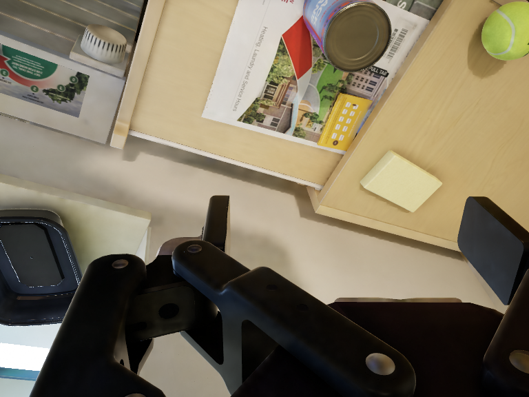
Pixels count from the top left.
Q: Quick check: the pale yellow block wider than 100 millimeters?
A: no
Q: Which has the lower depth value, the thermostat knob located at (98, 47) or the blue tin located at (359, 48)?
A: the blue tin
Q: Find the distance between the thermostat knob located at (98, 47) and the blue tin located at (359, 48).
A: 390 millimeters
